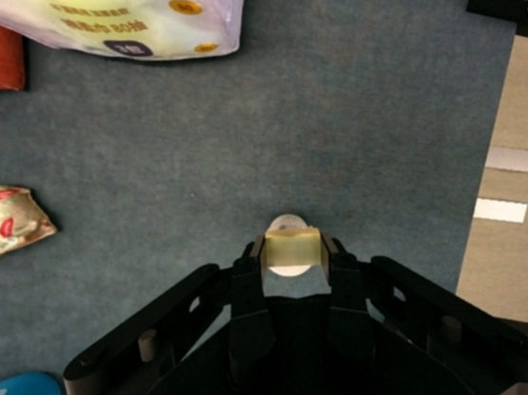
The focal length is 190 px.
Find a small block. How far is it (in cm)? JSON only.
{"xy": [293, 249], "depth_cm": 14.3}
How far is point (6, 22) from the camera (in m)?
0.157
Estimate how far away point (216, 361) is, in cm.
5.5
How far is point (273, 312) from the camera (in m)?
0.072
